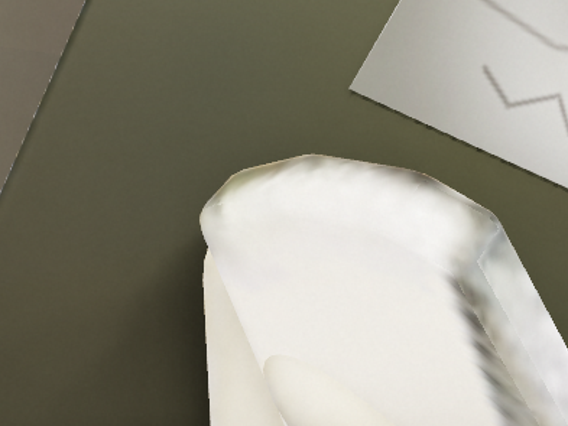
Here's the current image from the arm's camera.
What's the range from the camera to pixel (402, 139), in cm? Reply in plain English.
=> About 16.4cm.
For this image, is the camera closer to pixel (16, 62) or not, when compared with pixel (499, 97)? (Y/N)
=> N
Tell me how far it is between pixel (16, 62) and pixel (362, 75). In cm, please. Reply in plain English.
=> Around 102.8cm, point to point.
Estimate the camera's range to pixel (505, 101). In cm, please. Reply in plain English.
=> It's roughly 16.2cm from the lens.
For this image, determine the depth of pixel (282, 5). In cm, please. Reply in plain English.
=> It's about 16.2cm away.
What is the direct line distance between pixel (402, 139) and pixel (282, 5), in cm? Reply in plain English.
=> Approximately 2.6cm.
